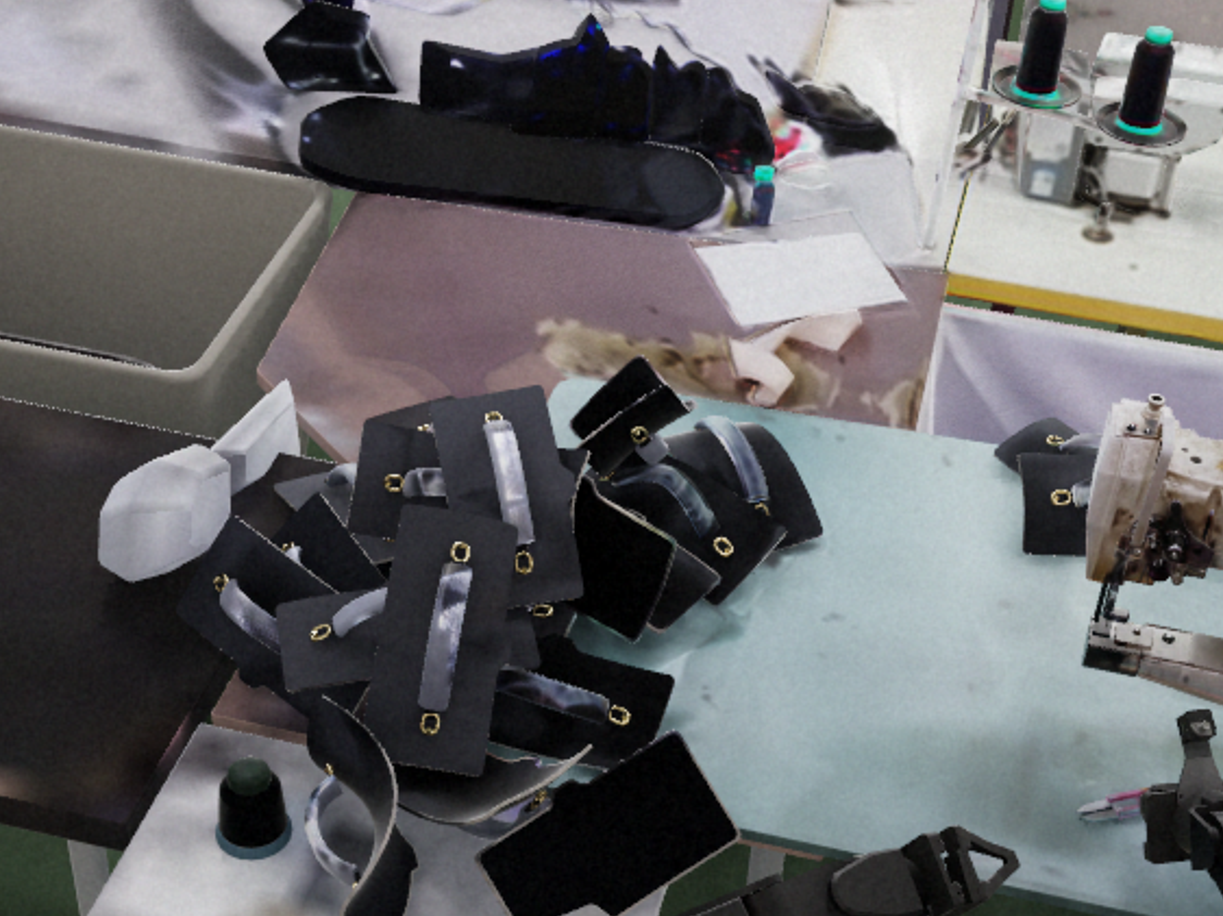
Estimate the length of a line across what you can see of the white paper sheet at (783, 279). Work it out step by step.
Physical size: about 23.6 cm
Edge pixels: (718, 287), (885, 268)
Size in the image = sqrt((885 - 718)^2 + (287 - 268)^2) = 168 px
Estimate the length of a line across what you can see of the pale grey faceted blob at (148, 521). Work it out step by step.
Physical size: about 15.2 cm
Edge pixels: (100, 546), (230, 481)
Size in the image = sqrt((230 - 100)^2 + (546 - 481)^2) = 145 px
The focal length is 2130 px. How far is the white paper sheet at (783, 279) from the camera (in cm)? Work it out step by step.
Depth = focal length * physical size / size in the image = 2130 * 23.6 / 168 = 299.2 cm
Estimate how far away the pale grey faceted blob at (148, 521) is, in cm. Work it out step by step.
Depth = focal length * physical size / size in the image = 2130 * 15.2 / 145 = 223.3 cm
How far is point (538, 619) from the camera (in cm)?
224.2
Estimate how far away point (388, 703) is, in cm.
205.8
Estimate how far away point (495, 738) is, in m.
2.122
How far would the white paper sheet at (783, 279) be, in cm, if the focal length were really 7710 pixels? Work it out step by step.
Depth = focal length * physical size / size in the image = 7710 * 23.6 / 168 = 1083.1 cm
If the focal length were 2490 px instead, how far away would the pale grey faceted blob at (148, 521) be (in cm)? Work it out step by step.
Depth = focal length * physical size / size in the image = 2490 * 15.2 / 145 = 261.0 cm
